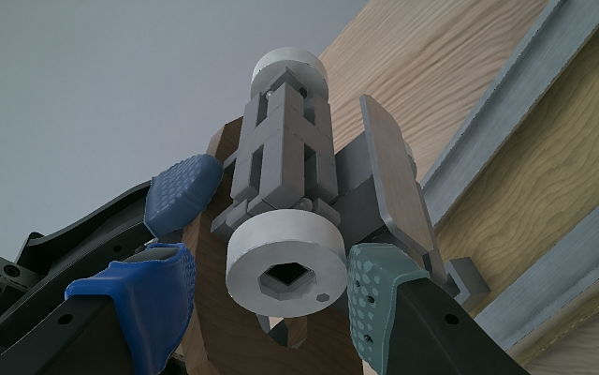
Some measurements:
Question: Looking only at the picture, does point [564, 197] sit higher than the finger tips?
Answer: yes

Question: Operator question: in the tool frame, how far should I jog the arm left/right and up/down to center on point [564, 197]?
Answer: right 154 mm and down 50 mm

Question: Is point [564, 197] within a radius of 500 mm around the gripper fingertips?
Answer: yes

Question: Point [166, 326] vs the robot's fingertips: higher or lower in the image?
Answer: lower

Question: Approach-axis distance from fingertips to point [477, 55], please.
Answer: roughly 232 mm

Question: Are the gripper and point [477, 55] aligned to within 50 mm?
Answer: no

